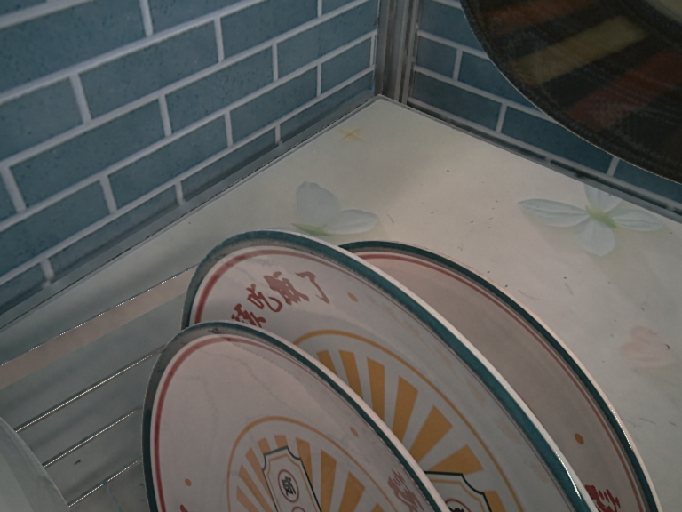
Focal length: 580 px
far object the surface at (654, 338) vs the metal wire dish rack near (97, 329) = surface at (654, 338)
the surface at (519, 125) distance to camera (cm) = 62.9
the surface at (19, 413) camera distance (cm) = 34.2
the surface at (654, 338) to the metal wire dish rack near (97, 329) straight line (cm) = 35.3
distance camera to the surface at (114, 3) (cm) = 38.0
